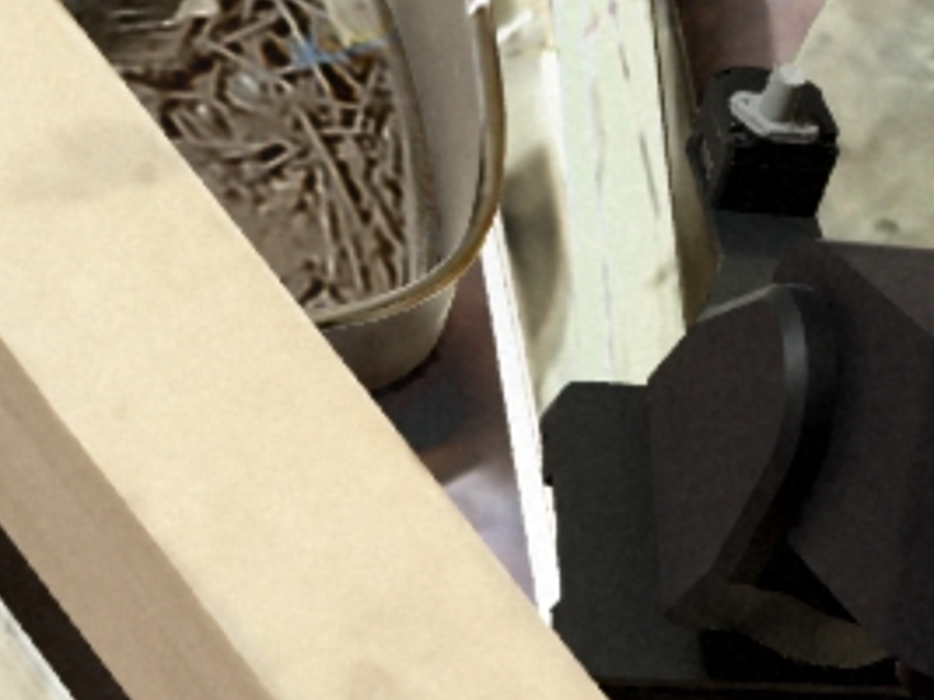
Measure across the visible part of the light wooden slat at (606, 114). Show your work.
True size: about 2.5 cm
Opposite edges: (563, 118), (664, 109)
Apparent size = sqrt((664 - 563)^2 + (118 - 109)^2) = 101 px
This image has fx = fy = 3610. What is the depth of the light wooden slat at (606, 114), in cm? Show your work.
Depth = focal length * true size / apparent size = 3610 * 2.5 / 101 = 89.4 cm
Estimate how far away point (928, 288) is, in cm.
65.5
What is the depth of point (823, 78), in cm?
97.3
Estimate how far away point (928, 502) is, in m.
0.63
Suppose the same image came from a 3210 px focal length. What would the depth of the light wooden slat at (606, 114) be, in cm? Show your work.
Depth = focal length * true size / apparent size = 3210 * 2.5 / 101 = 79.5 cm
